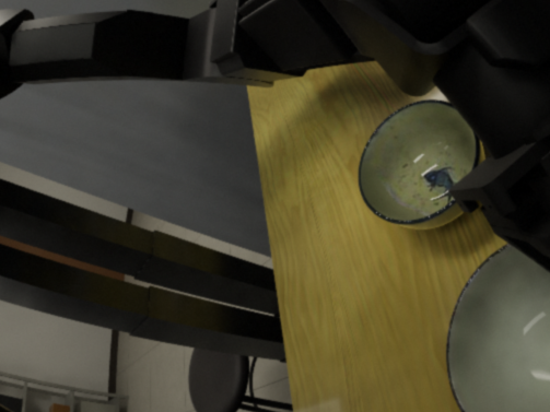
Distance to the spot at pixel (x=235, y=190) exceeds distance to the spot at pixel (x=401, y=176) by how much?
0.825 metres

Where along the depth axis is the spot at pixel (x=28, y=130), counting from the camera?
0.831 metres

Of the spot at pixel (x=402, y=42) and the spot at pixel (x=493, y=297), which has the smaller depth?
the spot at pixel (x=402, y=42)

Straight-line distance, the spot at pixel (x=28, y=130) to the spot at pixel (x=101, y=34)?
0.687 metres

